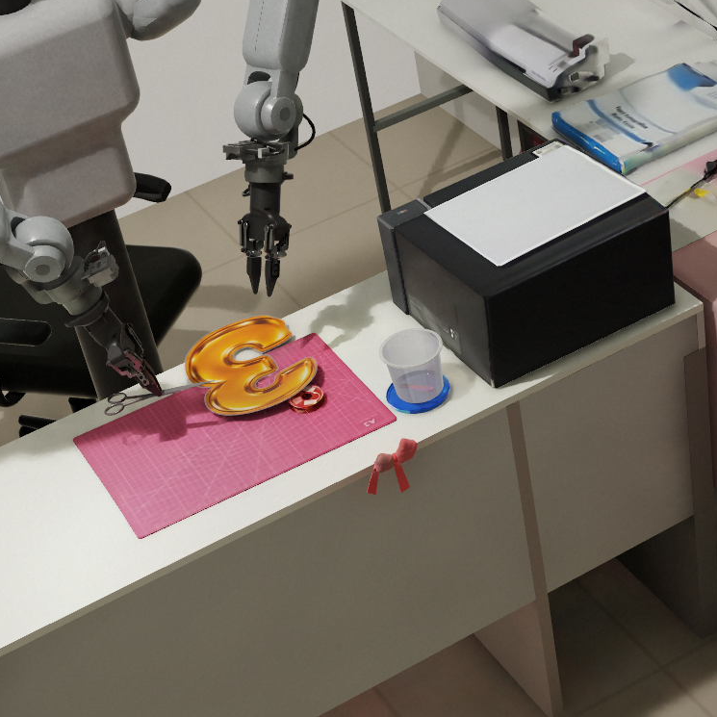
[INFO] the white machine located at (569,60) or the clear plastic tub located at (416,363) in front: The clear plastic tub.
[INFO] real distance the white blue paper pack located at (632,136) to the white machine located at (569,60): 0.29 metres.
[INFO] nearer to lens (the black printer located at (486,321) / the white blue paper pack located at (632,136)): The black printer.
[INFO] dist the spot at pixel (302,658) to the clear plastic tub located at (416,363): 0.51 metres.
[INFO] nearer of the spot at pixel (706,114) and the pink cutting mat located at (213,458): The pink cutting mat located at (213,458).
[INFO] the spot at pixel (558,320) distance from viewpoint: 2.77 metres.
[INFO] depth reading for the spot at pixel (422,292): 2.88 metres.
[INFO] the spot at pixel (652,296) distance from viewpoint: 2.84 metres.
